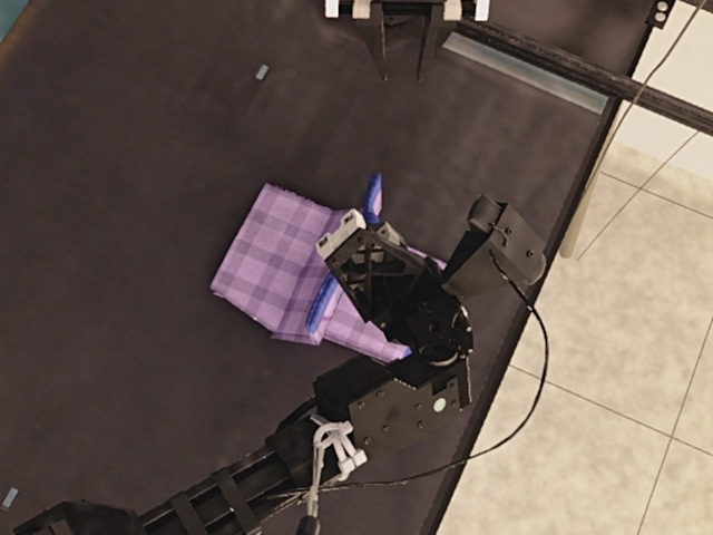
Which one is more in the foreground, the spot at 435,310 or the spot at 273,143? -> That's the spot at 435,310.
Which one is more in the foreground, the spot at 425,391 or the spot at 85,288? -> That's the spot at 425,391.
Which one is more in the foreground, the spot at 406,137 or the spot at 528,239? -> That's the spot at 528,239.
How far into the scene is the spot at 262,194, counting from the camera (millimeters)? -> Estimated at 1050 mm.
